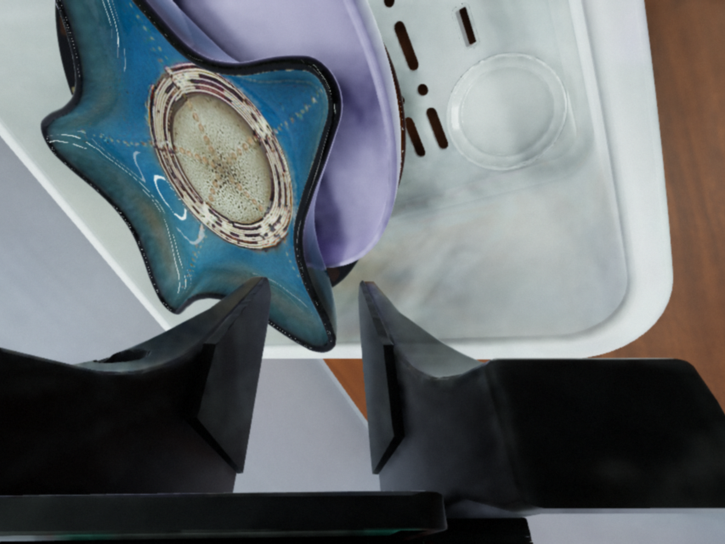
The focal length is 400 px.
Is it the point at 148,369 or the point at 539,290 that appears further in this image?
the point at 539,290

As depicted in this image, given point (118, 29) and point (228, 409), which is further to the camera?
point (118, 29)

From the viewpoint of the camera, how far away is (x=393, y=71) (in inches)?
8.99

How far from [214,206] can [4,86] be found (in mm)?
173

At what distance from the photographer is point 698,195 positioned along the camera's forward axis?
26.7 centimetres

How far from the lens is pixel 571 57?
0.753ft

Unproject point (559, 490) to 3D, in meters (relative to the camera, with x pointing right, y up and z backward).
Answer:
(0.016, -0.018, -0.033)

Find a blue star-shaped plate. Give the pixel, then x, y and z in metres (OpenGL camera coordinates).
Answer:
(238, 201), at (-0.073, 0.041, -0.231)

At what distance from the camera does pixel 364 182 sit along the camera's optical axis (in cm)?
18.9

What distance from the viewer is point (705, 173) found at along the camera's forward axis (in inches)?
10.18

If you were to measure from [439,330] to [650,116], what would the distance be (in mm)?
128

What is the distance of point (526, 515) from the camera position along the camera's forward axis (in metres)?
0.070

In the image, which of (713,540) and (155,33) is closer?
(155,33)

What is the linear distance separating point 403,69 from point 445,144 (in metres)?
0.068

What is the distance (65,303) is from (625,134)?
1.391 ft

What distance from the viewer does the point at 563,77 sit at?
0.239 m

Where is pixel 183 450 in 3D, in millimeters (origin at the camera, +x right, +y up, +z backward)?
(-35, -35, -77)

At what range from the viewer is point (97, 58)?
188 mm
